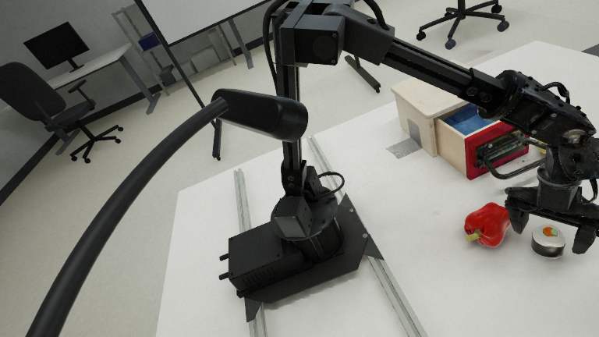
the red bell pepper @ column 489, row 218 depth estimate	43.8 centimetres
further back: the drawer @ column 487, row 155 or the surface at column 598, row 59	the surface at column 598, row 59
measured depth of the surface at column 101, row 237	13.7 centimetres
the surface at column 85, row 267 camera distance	12.9 centimetres
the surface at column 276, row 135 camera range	20.8 centimetres
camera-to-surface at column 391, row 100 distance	221.1 centimetres
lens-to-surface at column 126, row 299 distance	167.4 centimetres
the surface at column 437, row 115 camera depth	56.8 centimetres
